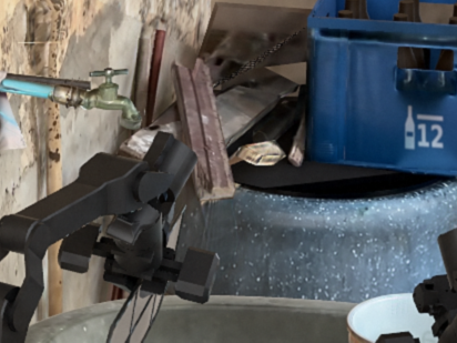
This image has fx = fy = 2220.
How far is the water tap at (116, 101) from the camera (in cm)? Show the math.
Physical size ≈ 6.6 cm
Edge pixels: (90, 90), (139, 111)
Size in the image = √((139 − 90)² + (111 − 90)²) = 53 px
Distance from the camera = focal length × physical size ÷ size in the image = 2220 × 6.6 ÷ 53 = 276.5 cm
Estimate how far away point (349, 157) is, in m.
3.63
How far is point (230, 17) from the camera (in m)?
3.73
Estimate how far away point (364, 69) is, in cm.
358.3
